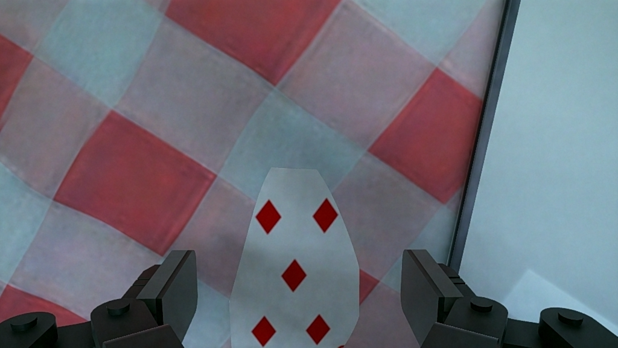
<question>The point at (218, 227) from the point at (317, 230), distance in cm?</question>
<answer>Approx. 4.0 centimeters.</answer>
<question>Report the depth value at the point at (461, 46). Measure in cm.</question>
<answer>Approx. 16.9 centimeters.</answer>
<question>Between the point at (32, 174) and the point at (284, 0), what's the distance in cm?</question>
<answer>Approx. 11.8 centimeters.</answer>
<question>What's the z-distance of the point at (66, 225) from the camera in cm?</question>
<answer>Approx. 17.8 centimeters.</answer>
